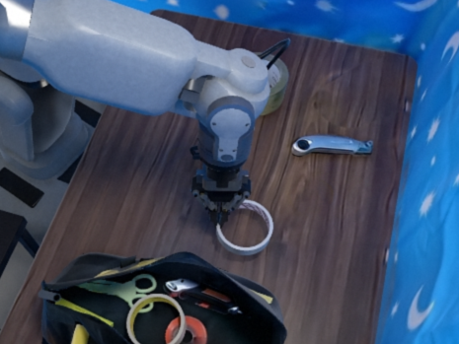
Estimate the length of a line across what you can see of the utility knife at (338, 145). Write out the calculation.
Real size ≈ 15.6 cm
Opposite edges: (292, 145), (372, 145)
Size in pixels = 372 − 292 = 80 px
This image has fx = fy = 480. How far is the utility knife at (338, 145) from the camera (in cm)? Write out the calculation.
Depth = focal length × real size / size in pixels = 480 × 15.6 / 80 = 93.6 cm
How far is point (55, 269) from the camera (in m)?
0.871
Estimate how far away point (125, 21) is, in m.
0.515
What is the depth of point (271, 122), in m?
0.993
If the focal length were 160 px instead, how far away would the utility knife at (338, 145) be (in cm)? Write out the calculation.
Depth = focal length × real size / size in pixels = 160 × 15.6 / 80 = 31.2 cm
